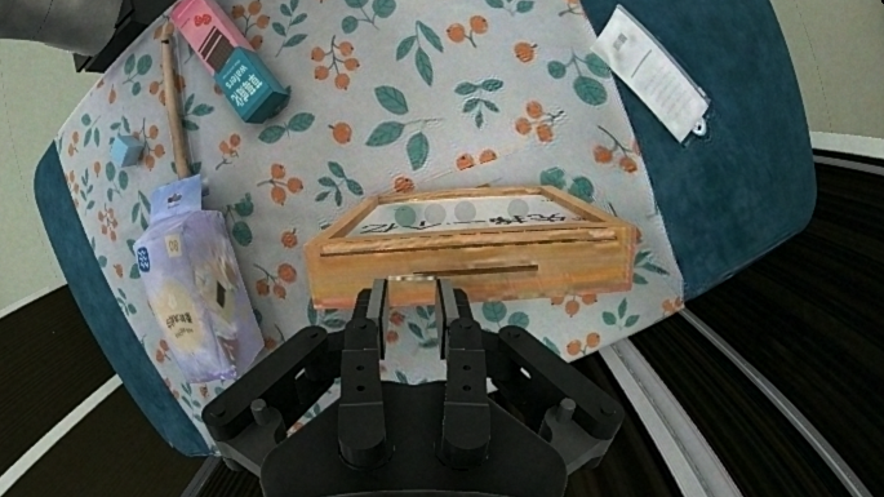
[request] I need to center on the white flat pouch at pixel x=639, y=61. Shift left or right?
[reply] right
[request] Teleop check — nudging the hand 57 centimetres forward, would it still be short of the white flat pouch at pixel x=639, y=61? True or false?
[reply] false
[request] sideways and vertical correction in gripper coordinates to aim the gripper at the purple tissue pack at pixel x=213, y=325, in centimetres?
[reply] 24.5 centimetres to the left, then 15.4 centimetres down
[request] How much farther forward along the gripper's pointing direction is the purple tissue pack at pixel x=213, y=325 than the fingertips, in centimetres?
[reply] 18.5 centimetres
